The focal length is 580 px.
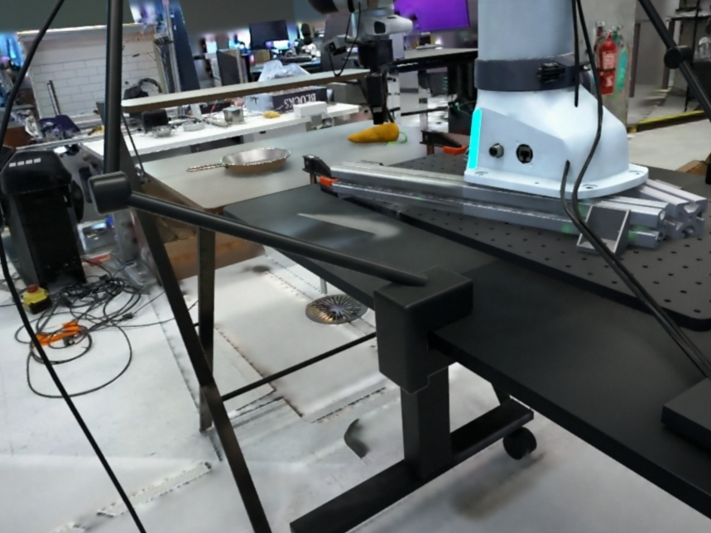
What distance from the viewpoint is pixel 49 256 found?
92.90 inches

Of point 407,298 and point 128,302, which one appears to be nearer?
point 407,298

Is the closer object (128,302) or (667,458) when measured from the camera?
(667,458)

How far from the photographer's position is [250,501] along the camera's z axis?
114.2 centimetres

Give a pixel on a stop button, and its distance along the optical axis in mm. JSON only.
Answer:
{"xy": [31, 304], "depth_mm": 2220}

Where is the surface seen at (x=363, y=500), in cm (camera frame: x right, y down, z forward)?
(1.6, 44.8, 113.0)

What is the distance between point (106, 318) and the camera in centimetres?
213.4

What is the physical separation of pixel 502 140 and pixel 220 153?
783 millimetres

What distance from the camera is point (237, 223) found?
52.2cm

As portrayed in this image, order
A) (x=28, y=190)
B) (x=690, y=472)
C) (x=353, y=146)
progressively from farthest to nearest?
(x=28, y=190)
(x=353, y=146)
(x=690, y=472)

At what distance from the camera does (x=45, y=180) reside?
2241 millimetres

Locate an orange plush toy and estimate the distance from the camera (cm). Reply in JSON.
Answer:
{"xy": [388, 132], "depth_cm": 125.0}

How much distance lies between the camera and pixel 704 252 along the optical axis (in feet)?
1.92

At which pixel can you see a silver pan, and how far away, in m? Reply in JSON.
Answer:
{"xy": [234, 161], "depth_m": 1.160}

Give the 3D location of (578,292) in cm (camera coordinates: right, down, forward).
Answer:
(21.4, 2.5, 55.6)

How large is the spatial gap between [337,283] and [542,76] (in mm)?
322

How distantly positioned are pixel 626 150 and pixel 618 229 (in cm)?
11.6

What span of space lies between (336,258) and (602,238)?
0.30 meters

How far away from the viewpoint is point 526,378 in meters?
0.44

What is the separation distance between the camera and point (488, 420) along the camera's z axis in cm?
131.3
